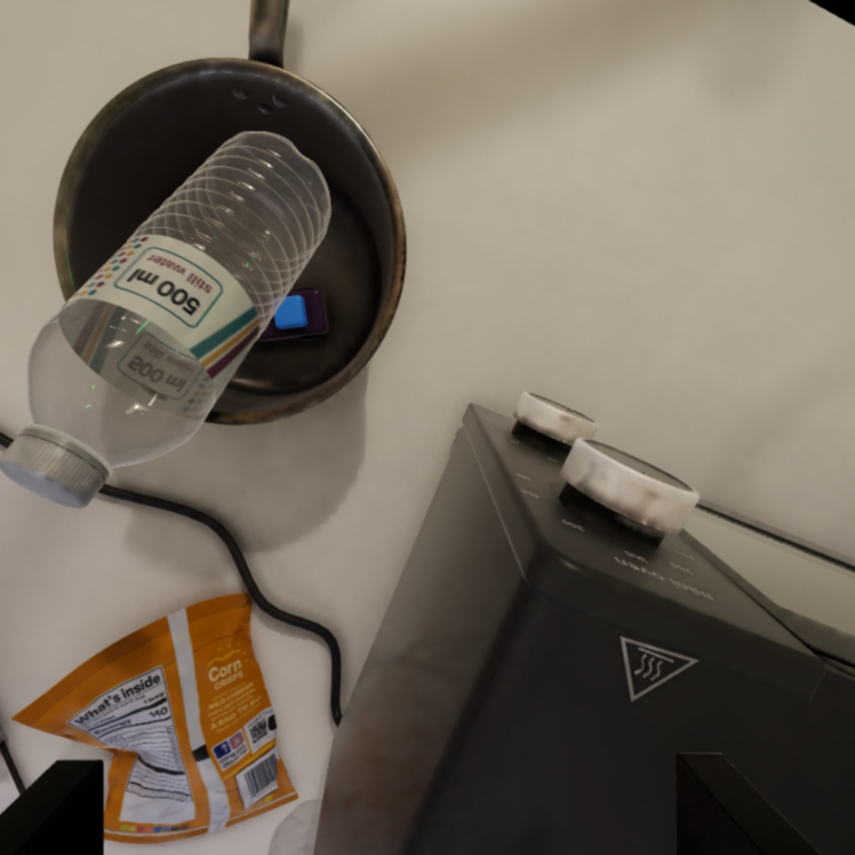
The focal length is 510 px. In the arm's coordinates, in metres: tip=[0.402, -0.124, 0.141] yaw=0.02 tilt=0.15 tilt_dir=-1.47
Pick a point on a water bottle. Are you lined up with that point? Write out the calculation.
Water bottle: pixel (187, 279)
Spot straight below the gripper: (394, 477)
Gap right in the picture ≈ -0.076 m
Gap up in the picture ≈ 0.103 m
Picture right, in the arm's axes = (cos(yaw), sin(yaw)) = (cos(0.02), sin(0.02)) = (1.000, 0.020)
Picture up, in the arm's axes = (-sin(yaw), cos(yaw)) = (-0.020, 1.000)
Move = gap right · picture right + gap up · picture up = -0.076 · (1.000, 0.020) + 0.103 · (-0.020, 1.000) = (-0.078, 0.101) m
New position = tip + move = (0.402, -0.124) + (-0.078, 0.101) = (0.324, -0.023) m
Length of the move = √((-0.078)² + 0.101²) = 0.128 m
Lined up (within 0.02 m)? 0.128 ≥ 0.02, so no
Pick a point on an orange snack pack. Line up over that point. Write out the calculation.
Orange snack pack: pixel (205, 689)
Spot straight below the gripper: (394, 477)
Gap right in the picture ≈ -0.118 m
Gap up in the picture ≈ -0.129 m
Picture right, in the arm's axes = (cos(yaw), sin(yaw)) = (cos(0.02), sin(0.02)) = (1.000, 0.020)
Picture up, in the arm's axes = (-sin(yaw), cos(yaw)) = (-0.020, 1.000)
Move = gap right · picture right + gap up · picture up = -0.118 · (1.000, 0.020) + (-0.129) · (-0.020, 1.000) = (-0.115, -0.131) m
New position = tip + move = (0.402, -0.124) + (-0.115, -0.131) = (0.287, -0.255) m
Length of the move = √((-0.115)² + (-0.131)²) = 0.174 m
Lined up before the move (within 0.02 m)? 0.174 ≥ 0.02, so no
